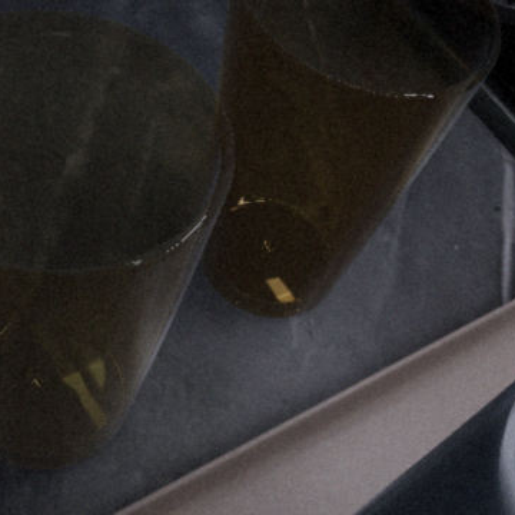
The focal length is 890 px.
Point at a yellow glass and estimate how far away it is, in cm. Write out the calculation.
Location: (3, 199)
Opposite edges: (1, 11), (137, 395)
Apparent span = √((137 - 1)² + (395 - 11)²) = 407 px
Actual span ≈ 11.5 cm
Depth = focal length · actual span / apparent span = 890 · 11.5 / 407 = 25.1 cm
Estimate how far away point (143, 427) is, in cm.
32.2
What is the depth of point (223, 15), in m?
0.46
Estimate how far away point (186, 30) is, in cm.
44.7
